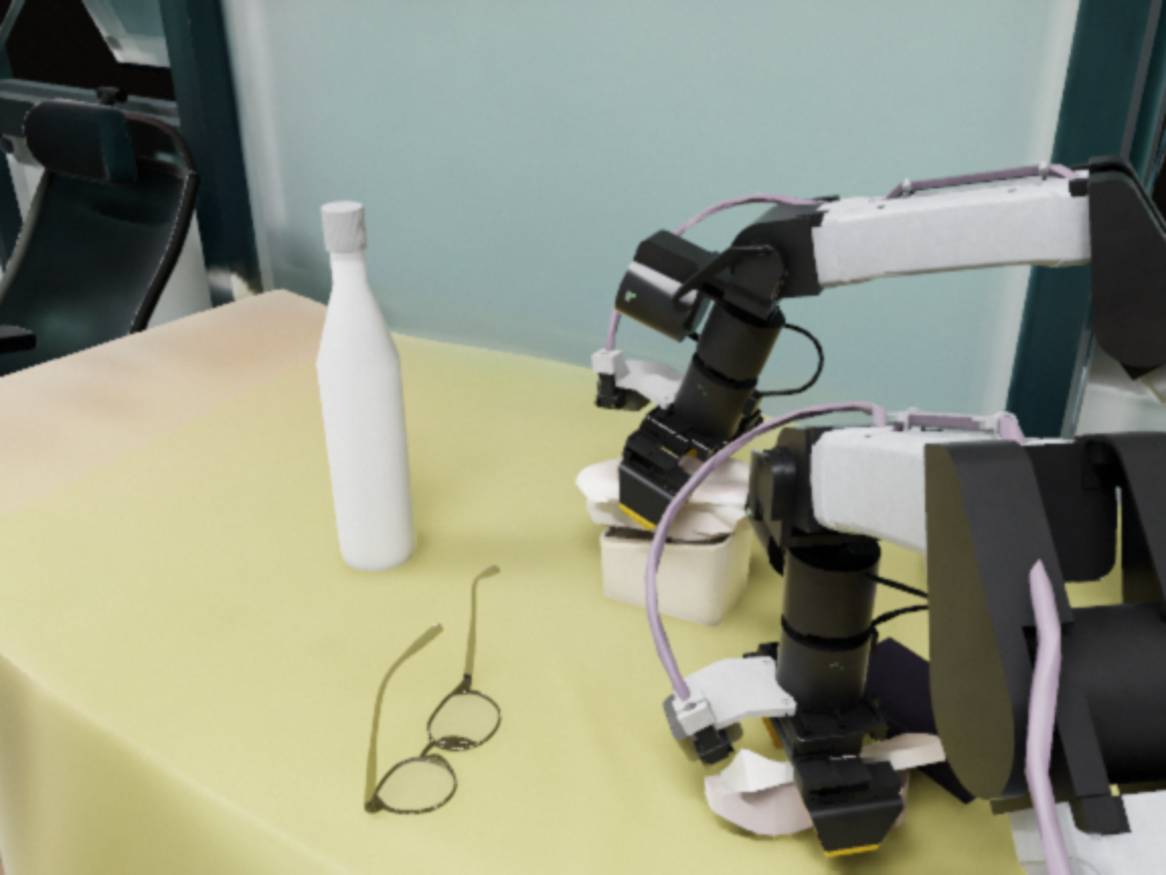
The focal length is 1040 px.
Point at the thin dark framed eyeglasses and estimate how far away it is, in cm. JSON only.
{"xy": [399, 794], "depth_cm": 71.8}
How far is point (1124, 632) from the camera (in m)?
0.35
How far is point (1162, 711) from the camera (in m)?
0.34
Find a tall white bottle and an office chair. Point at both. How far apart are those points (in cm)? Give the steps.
Tall white bottle: at (369, 481), depth: about 93.1 cm
Office chair: at (126, 250), depth: about 205.1 cm
Offset across the image: about 85.3 cm
Depth offset = 205.1 - 93.1 = 112.0 cm
Distance = sqrt(offset across the image^2 + depth offset^2) = sqrt(85.3^2 + 112.0^2) = 140.8 cm
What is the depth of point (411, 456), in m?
1.19
